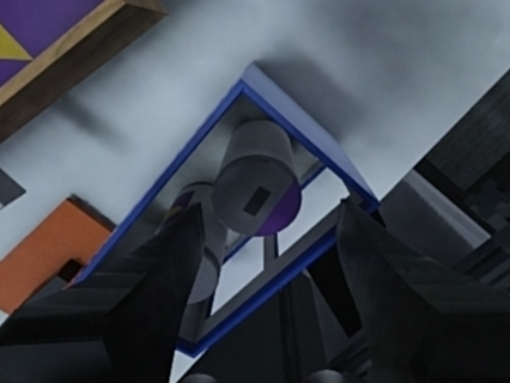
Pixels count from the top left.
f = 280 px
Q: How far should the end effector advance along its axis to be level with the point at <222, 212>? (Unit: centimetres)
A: Something like 1.4 cm.
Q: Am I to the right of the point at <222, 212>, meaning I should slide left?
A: yes
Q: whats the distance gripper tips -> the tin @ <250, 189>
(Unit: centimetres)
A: approx 1.8 cm
